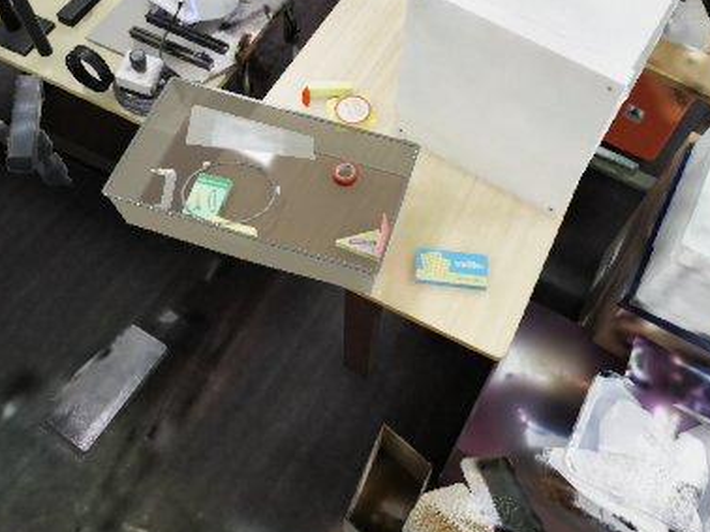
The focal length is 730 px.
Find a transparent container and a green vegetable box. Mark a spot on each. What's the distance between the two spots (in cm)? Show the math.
Transparent container: pixel (310, 190), depth ≈ 146.3 cm
Green vegetable box: pixel (211, 187), depth ≈ 142.8 cm
Gap across the image ≈ 19.0 cm
Depth gap = 146.3 − 142.8 = 3.5 cm
Total distance = √(gap across the image² + depth gap²) = √(19.0² + 3.5²) = 19.3 cm
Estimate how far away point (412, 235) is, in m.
1.43
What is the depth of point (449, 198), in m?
1.49
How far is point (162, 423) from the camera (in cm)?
203.8
